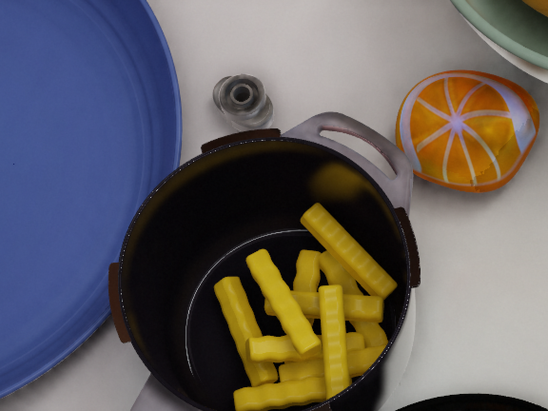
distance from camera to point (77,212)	745 millimetres.
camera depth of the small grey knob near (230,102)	746 millimetres.
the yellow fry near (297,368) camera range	701 millimetres.
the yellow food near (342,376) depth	685 millimetres.
